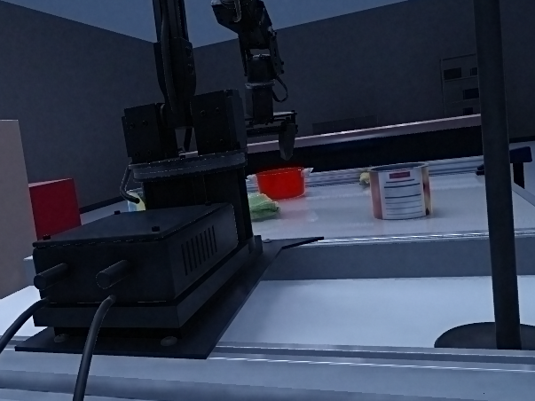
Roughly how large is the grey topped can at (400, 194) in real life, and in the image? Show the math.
True span ≈ 5.6 cm
Edge pixels: (398, 171), (403, 219)
Span in the image = √((403 - 398)² + (219 - 171)²) = 48 px
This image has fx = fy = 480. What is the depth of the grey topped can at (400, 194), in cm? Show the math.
Distance = focal length · true span / span in the image = 480 · 5.6 / 48 = 56.0 cm
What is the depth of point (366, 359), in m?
0.217
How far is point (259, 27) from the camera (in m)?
0.592
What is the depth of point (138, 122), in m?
0.391
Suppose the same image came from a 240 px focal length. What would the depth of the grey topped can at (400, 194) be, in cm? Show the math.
Distance = focal length · true span / span in the image = 240 · 5.6 / 48 = 28.0 cm
